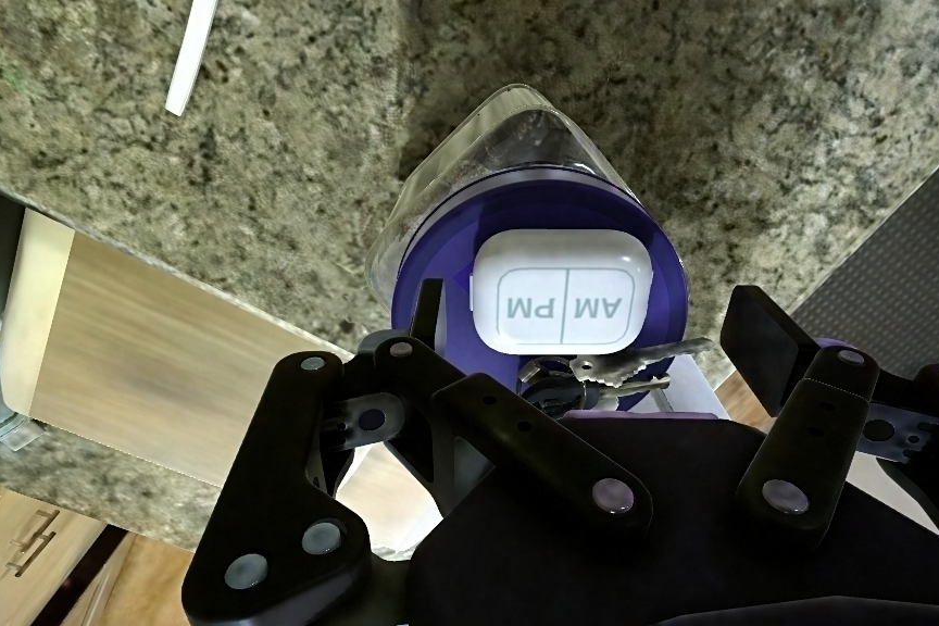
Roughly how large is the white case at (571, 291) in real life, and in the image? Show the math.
Physical size ≈ 5.9 cm
Opposite edges: (469, 291), (649, 291)
Apparent size = 649 - 469 = 180 px
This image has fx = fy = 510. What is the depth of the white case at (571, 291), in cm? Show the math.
Distance from the camera = focal length * physical size / apparent size = 510 * 5.9 / 180 = 16.7 cm
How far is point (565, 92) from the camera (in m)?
0.32
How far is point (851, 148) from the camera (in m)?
0.34
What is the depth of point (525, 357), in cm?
20.2
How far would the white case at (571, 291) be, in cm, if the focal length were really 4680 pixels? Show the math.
Distance from the camera = focal length * physical size / apparent size = 4680 * 5.9 / 180 = 153.4 cm
